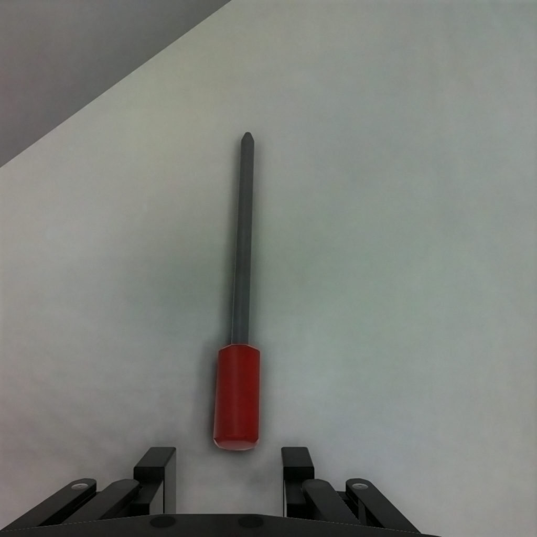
**Operator check: the spot at x=64, y=374 left or right of TCP?**
left

**Give the lateral move that would center the gripper on the red-handled rod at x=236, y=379. I need it in metres. Leave out the unit. Use signs: + is left.**
-0.001

**How far in front of the tool tip does the red-handled rod sit along the gripper's pointing direction, ignoring sideways offset? I need it in metres. Leave out the unit.**
0.021

**Quick check: fingertips to the spot at x=64, y=374, along the approach axis, how far? I need it in metres. Leave out the unit.**
0.037

**Please give the three-axis offset from the jaws to the spot at x=114, y=173. I need it in metres. Leave out the unit. Positive means left and up and forward.**
[+0.055, +0.104, +0.079]

**Across and up/down, how far is the spot at x=237, y=324 from where the TCP is pointing? I need it in metres. Leave out the unit. Count left and up as positive.**
[-0.001, +0.042]

**how far is the red-handled rod off the gripper line vertically in the hand cam
I need it in metres. Leave out the unit. Use signs: + is up.**
+0.025

**Report the spot at x=64, y=374's offset above or below the gripper's aim line in the gripper frame. I need it in metres. Leave out the unit. Positive means up.**
+0.024

